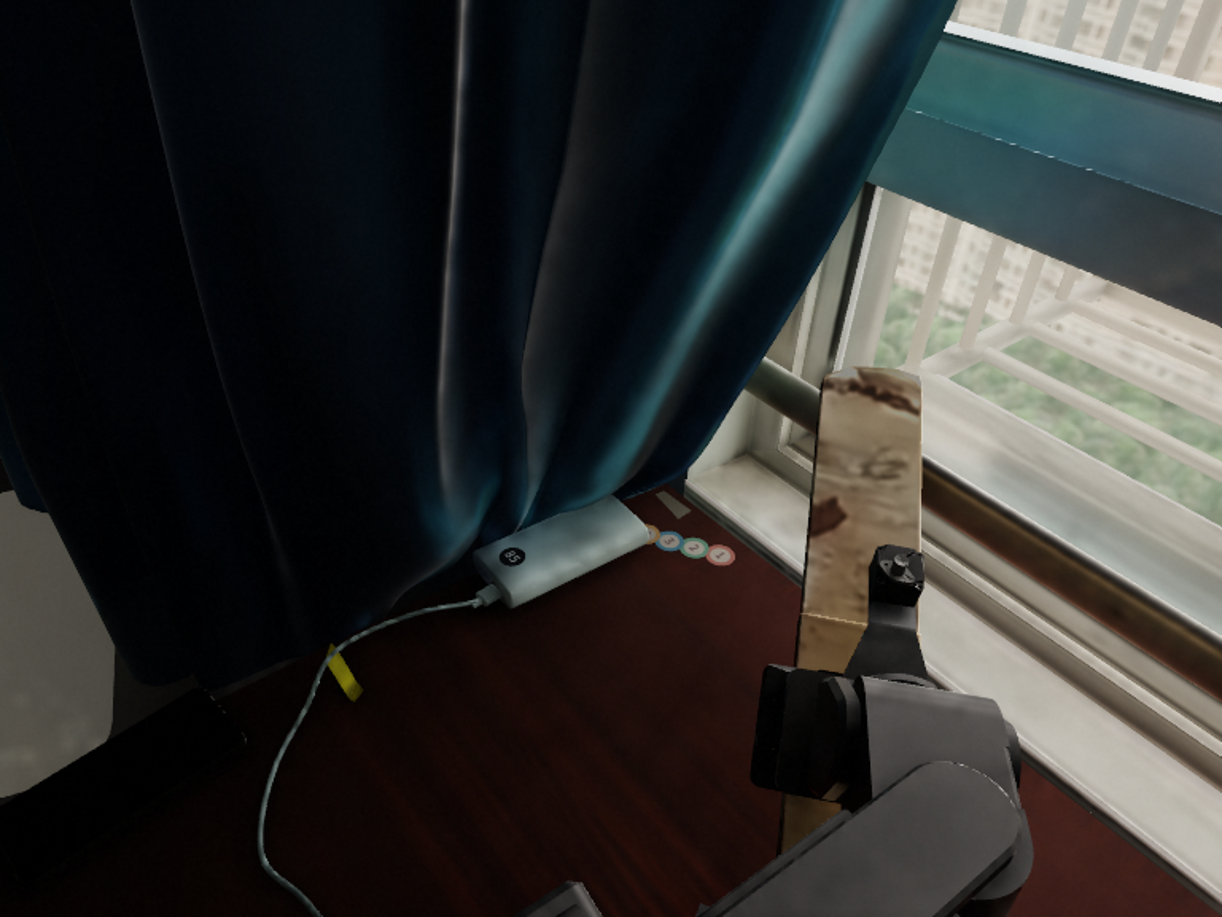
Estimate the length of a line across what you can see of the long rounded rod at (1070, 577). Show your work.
Real span ≈ 3.4 cm
Endpoints: (1059, 595), (1086, 554)
Span in pixels = √((1086 - 1059)² + (595 - 554)²) = 49 px
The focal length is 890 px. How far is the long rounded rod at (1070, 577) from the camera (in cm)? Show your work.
Distance from the camera = focal length · real span / span in pixels = 890 · 3.4 / 49 = 61.8 cm
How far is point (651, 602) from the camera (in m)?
0.786
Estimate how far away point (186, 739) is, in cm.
65.3
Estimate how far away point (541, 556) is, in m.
0.793
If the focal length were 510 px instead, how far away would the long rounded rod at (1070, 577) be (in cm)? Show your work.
Distance from the camera = focal length · real span / span in pixels = 510 · 3.4 / 49 = 35.4 cm
